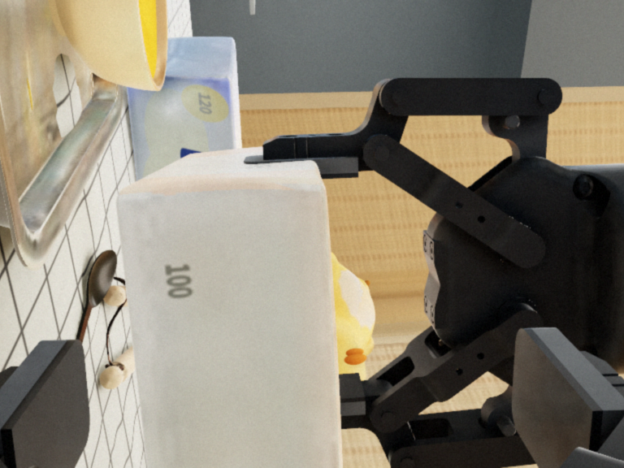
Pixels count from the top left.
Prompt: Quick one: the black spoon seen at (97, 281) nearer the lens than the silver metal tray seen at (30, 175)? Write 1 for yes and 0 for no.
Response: 0

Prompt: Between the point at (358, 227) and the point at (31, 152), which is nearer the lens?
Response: point at (31, 152)

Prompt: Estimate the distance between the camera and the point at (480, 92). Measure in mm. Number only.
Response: 236

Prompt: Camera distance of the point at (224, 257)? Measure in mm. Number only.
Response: 186

